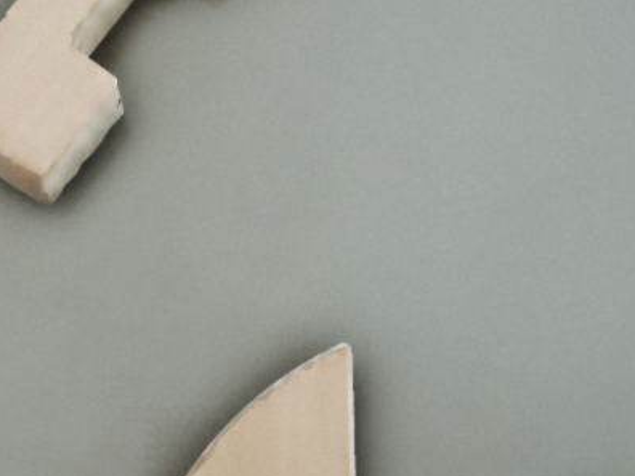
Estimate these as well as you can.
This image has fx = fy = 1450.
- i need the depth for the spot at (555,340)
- 0.13 m
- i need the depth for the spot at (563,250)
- 0.13 m
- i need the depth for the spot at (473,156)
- 0.13 m
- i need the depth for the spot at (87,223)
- 0.13 m
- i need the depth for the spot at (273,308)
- 0.13 m
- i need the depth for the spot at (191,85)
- 0.13 m
